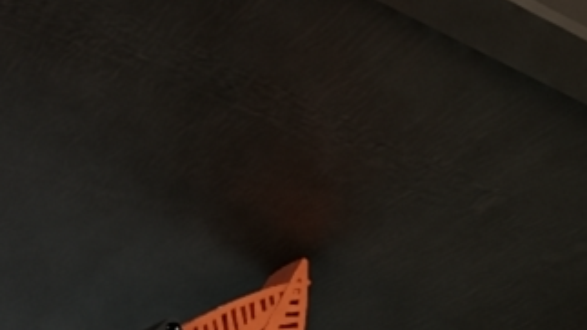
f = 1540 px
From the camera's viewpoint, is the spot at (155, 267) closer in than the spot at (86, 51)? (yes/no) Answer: No.
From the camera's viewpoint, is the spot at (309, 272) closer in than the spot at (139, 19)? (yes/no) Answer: No.
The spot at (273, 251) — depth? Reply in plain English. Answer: I'd estimate 17.1 in.
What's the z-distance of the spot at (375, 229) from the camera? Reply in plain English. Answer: Roughly 16.1 in from the viewpoint.
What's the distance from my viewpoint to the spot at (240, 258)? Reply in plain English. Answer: About 17.4 in.
